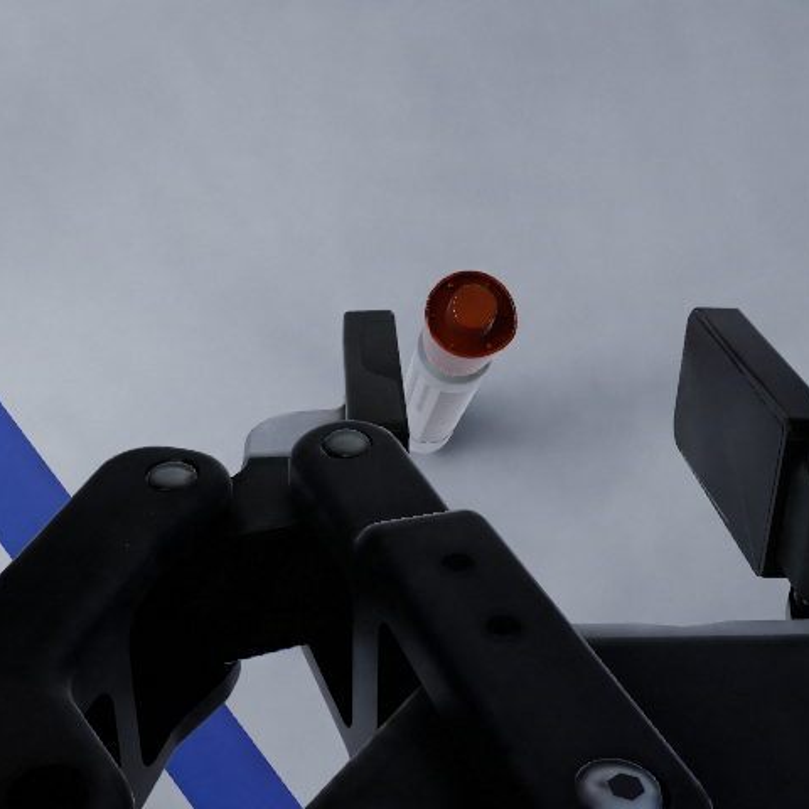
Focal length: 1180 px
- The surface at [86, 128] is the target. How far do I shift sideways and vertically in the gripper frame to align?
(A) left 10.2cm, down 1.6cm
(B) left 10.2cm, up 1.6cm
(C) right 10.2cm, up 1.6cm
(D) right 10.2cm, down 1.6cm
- (A) left 10.2cm, down 1.6cm
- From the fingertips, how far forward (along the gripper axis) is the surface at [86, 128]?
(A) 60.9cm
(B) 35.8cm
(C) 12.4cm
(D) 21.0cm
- (D) 21.0cm
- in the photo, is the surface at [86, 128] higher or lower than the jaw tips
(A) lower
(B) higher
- (B) higher
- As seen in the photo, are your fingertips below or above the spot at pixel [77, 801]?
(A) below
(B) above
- (B) above
